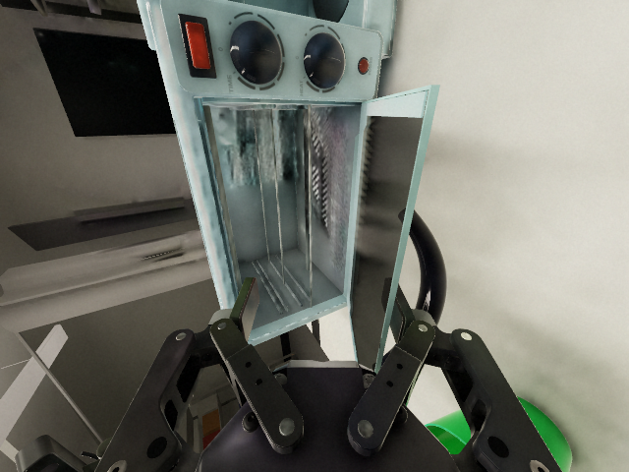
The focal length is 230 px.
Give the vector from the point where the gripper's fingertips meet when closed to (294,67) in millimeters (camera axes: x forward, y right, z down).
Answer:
(7, -19, -159)

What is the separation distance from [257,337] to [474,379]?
0.237 meters

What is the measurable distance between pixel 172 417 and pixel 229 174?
1.022ft

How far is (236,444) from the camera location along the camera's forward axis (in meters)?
0.077

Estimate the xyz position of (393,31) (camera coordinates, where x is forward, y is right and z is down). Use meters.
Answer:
(0.218, 0.074, -0.190)

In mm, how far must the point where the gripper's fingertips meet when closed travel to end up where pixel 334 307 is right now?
170

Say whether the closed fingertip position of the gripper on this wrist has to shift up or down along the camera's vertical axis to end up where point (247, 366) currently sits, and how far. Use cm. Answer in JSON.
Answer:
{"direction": "down", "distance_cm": 2.3}

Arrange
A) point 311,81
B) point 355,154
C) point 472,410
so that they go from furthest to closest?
1. point 355,154
2. point 311,81
3. point 472,410

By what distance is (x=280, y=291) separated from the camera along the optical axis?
355 millimetres

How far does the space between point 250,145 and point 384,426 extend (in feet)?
1.172

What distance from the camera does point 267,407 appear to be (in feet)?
0.265

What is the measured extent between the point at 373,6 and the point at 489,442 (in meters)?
0.283

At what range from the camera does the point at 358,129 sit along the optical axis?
0.243m

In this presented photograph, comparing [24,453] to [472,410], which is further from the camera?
[24,453]

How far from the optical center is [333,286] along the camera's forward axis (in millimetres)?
365

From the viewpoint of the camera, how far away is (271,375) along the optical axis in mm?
91

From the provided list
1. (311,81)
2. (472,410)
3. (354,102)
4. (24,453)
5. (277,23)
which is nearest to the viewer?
(472,410)

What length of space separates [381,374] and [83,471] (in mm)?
507

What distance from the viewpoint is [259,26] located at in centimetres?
15.5

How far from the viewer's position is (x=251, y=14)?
0.509 ft

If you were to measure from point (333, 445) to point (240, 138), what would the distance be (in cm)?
35.5

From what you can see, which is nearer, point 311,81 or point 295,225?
point 311,81

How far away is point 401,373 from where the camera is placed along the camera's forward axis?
0.301ft

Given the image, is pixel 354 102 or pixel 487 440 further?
pixel 354 102

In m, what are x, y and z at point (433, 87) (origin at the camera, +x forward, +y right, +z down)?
(0.088, 0.045, -0.056)

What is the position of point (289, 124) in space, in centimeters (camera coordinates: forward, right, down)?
(36.5, -3.9, -17.3)

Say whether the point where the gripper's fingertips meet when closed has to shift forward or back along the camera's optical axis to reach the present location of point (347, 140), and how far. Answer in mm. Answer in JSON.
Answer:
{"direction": "forward", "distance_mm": 89}
